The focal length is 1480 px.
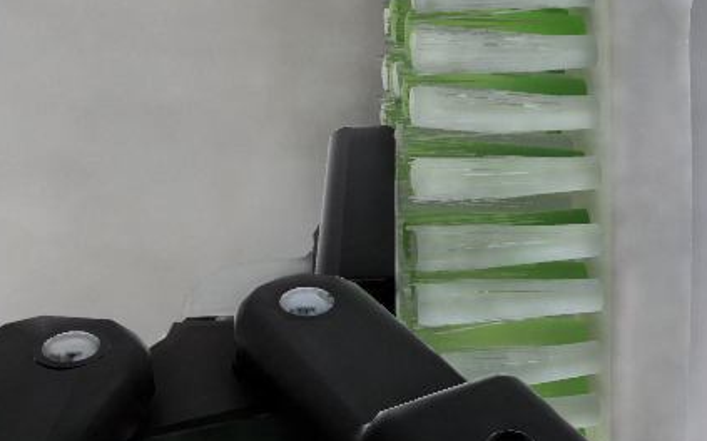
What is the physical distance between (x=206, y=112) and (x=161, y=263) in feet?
0.074

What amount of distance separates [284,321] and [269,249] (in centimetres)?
8.0

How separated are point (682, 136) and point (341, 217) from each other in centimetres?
3.4

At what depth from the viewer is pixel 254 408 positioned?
118mm

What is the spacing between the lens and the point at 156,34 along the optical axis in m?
0.186

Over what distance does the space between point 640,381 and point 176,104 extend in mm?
74

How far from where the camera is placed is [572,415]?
5.91 inches

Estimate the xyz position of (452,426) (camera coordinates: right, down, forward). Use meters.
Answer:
(0.006, 0.013, 0.097)

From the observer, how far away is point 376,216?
0.140 metres

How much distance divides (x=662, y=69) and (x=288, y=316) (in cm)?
4.6

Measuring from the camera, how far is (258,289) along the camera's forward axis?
0.403 feet

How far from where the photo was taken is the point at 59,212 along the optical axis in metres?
0.197

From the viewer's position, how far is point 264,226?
7.75 inches

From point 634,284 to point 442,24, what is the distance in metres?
0.032

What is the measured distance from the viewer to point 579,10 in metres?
0.150

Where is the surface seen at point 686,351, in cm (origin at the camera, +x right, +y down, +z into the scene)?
(3.3, 1.3, 14.6)

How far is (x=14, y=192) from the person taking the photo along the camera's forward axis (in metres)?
0.196

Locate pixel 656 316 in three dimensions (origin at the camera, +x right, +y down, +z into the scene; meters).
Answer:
(0.030, 0.009, 0.144)
